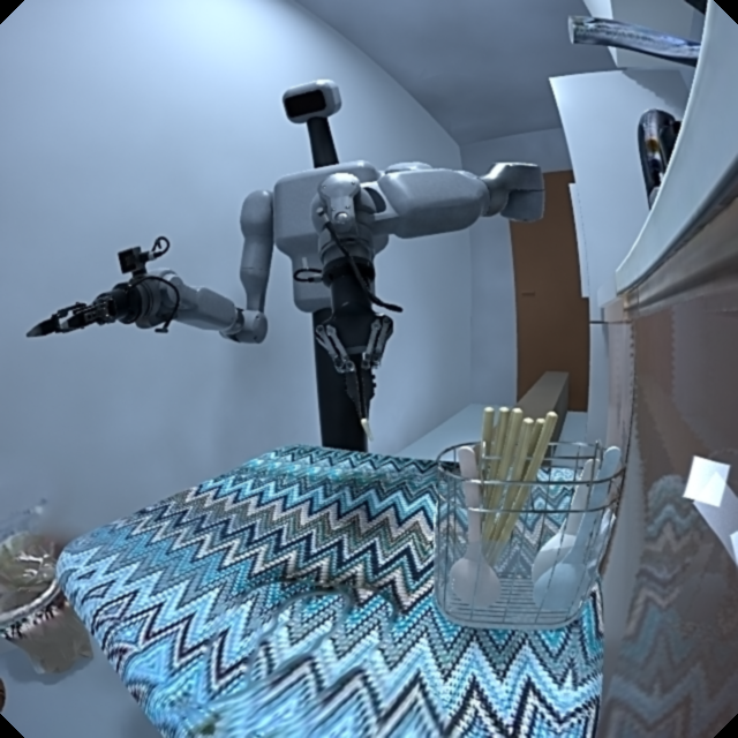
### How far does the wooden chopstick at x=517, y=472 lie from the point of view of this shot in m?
0.201 meters

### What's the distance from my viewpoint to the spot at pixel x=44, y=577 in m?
0.425 meters

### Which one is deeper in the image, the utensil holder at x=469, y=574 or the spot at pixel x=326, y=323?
The spot at pixel x=326, y=323

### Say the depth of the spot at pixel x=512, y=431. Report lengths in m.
0.193 meters

